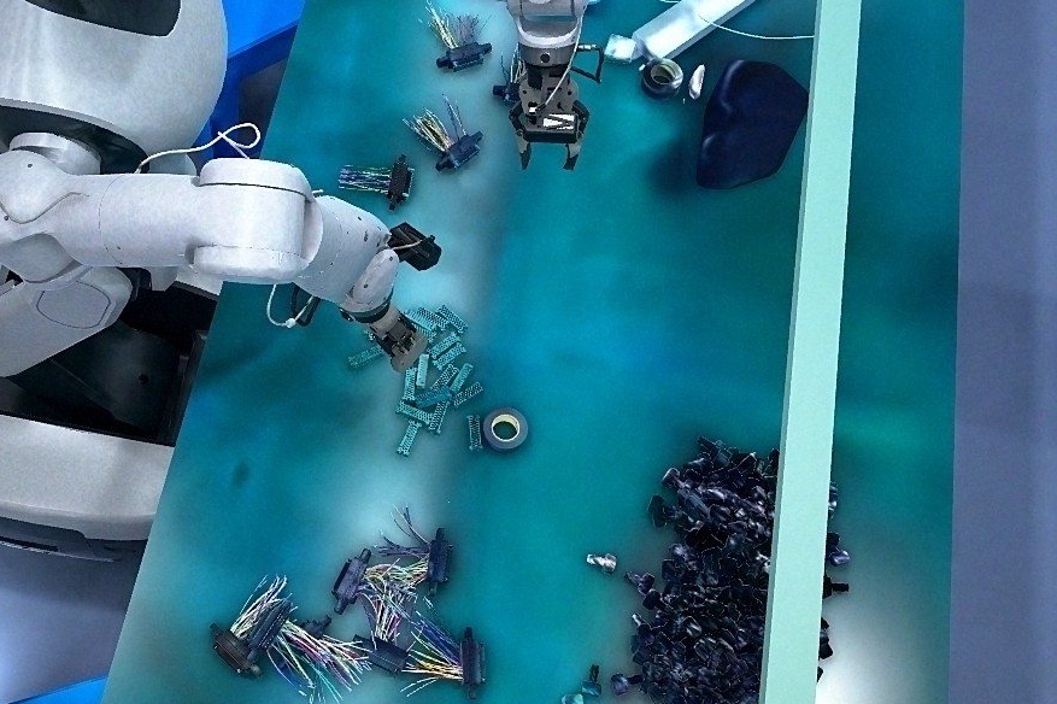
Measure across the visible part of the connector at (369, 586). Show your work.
Real span ≈ 11.2 cm
Edges: (343, 567), (410, 618)
Apparent span = √((410 − 343)² + (618 − 567)²) = 84 px
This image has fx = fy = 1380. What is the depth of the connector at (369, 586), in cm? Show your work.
Depth = focal length × real span / apparent span = 1380 × 11.2 / 84 = 184.0 cm
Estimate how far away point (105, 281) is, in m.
1.887
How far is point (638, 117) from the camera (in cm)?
219.5
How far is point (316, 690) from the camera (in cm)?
177.6
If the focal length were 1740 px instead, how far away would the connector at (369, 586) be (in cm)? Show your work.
Depth = focal length × real span / apparent span = 1740 × 11.2 / 84 = 232.0 cm
